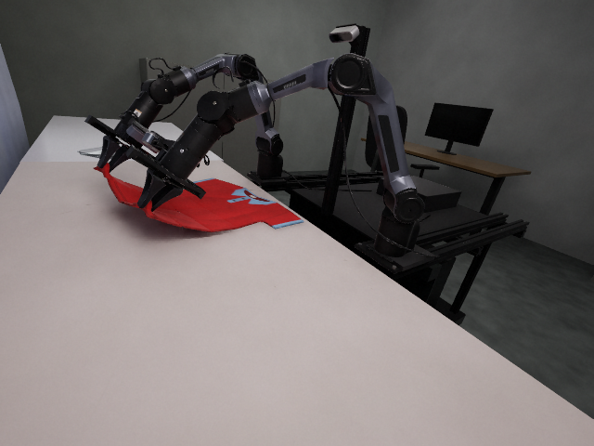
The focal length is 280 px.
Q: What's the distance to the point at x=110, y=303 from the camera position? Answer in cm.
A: The distance between the lens and the point at x=110, y=303 is 43.2 centimeters.
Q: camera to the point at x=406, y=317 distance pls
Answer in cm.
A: The point at x=406, y=317 sits 49.5 centimeters from the camera.
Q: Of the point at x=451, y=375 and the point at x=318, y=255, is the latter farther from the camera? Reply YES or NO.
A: YES.
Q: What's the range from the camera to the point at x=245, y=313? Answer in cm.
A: The distance between the lens and the point at x=245, y=313 is 45.1 centimeters.
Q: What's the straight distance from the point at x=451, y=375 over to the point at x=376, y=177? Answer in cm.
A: The distance from the point at x=451, y=375 to the point at x=376, y=177 is 113.1 centimeters.
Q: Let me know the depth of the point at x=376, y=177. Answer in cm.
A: Relative to the camera, the point at x=376, y=177 sits at a depth of 141.6 centimeters.
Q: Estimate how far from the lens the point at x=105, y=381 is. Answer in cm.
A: The point at x=105, y=381 has a depth from the camera of 32.4 centimeters.
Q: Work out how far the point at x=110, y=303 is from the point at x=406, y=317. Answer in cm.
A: A string stretched from the point at x=110, y=303 to the point at x=406, y=317 would measure 49.0 centimeters.
